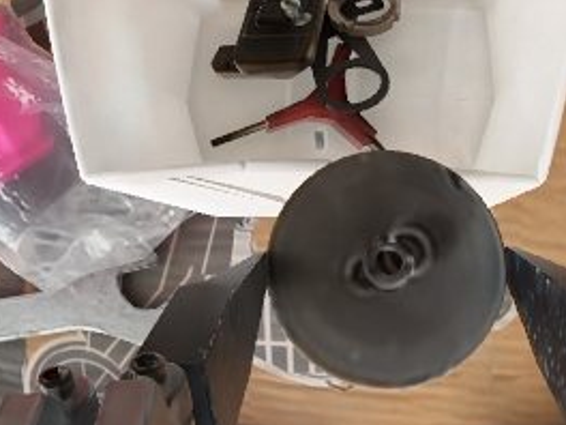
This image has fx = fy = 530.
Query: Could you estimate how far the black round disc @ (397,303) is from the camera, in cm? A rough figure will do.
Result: 12 centimeters.
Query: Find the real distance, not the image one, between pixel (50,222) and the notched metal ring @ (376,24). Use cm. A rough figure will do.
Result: 20 centimeters.
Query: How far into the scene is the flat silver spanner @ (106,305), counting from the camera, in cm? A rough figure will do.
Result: 30 centimeters.
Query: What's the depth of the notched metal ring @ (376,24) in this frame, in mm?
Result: 249 millimeters.
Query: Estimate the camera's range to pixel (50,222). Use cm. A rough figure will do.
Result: 26 centimeters.
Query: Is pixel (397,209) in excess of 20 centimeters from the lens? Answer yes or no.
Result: No.
